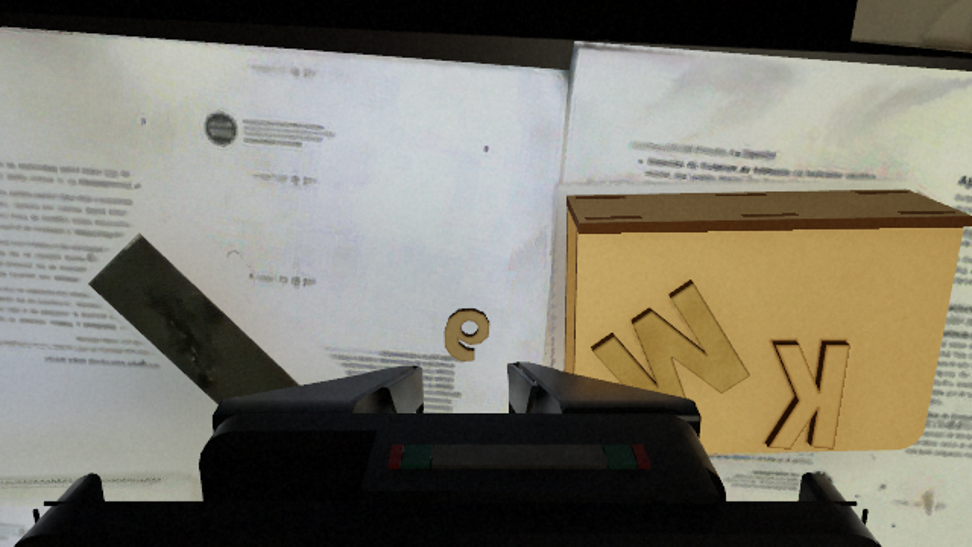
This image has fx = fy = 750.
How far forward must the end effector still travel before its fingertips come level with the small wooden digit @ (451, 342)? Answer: I'd say 4.1cm.
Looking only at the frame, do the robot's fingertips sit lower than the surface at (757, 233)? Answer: Yes.
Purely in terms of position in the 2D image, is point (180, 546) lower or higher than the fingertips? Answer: In the 2D image, point (180, 546) appears lower than the fingertips.
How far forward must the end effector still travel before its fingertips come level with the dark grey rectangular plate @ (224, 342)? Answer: I'd say 4.2cm.
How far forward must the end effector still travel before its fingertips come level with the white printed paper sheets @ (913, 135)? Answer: I'd say 4.5cm.
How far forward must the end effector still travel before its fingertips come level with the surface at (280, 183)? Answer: I'd say 4.4cm.
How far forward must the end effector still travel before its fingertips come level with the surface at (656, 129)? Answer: I'd say 4.5cm.
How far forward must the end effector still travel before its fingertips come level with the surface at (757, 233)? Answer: I'd say 1.6cm.
